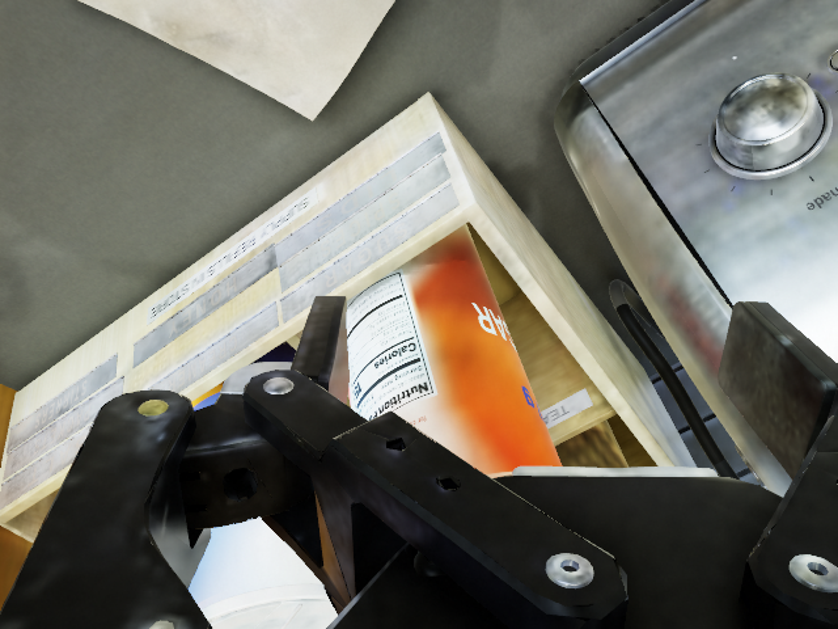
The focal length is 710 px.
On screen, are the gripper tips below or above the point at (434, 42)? The gripper tips appear below the point at (434, 42) in the image.
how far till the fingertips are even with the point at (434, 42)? The approach-axis offset between the TCP and the point at (434, 42) is 179 mm.
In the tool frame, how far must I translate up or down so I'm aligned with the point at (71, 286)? The gripper's vertical error to the point at (71, 286), expressed in its own frame, is 70 mm down.
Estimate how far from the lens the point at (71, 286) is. The point at (71, 286) has a depth from the camera of 370 mm.
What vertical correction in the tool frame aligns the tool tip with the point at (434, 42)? Measured in the wrist cam image, the point at (434, 42)'s vertical distance from the end effector's aim line is 49 mm up.
